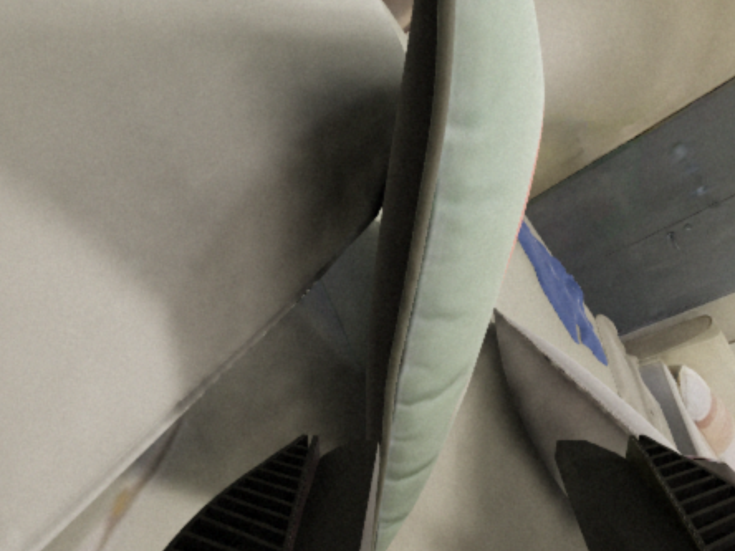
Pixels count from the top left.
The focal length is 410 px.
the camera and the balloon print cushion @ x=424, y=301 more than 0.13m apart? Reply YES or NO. YES
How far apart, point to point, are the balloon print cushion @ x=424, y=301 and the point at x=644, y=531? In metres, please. 0.120m
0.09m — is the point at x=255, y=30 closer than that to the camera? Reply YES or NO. NO
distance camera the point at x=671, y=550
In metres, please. 0.075m
